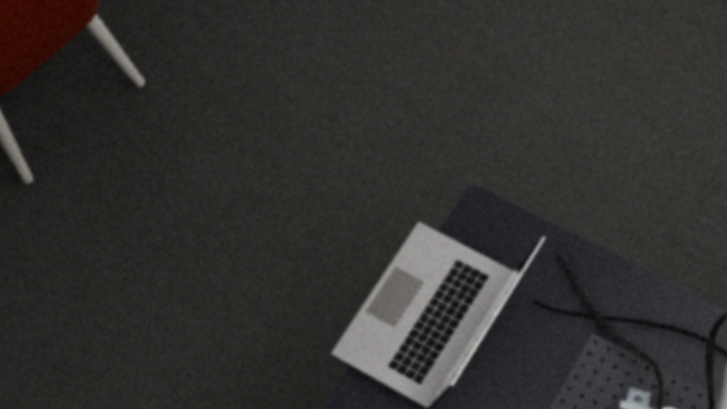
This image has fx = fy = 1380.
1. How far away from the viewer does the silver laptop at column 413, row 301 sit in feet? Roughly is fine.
Looks like 8 ft.
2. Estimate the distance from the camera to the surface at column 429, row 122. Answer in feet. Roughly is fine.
Approximately 12 ft.
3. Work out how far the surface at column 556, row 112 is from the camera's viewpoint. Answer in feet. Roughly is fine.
Its depth is about 12 ft.
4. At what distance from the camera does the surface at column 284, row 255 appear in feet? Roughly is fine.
11 ft from the camera.
